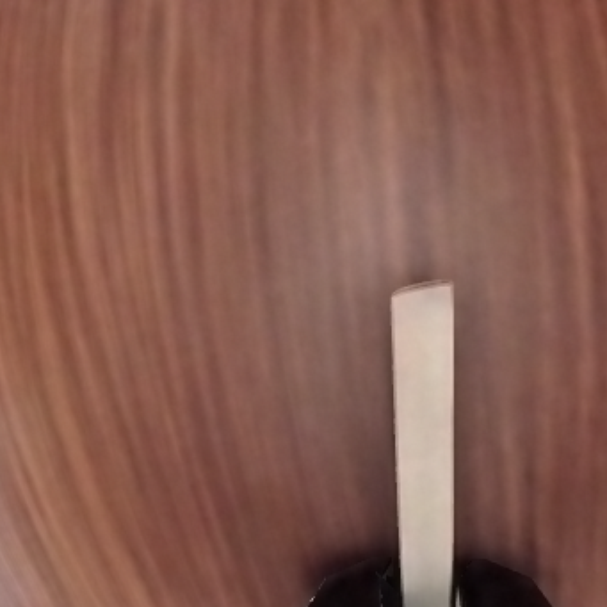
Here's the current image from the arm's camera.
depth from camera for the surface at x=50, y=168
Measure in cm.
7.6 cm

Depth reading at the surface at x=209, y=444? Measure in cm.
7.4 cm

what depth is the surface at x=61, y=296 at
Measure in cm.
7.8 cm

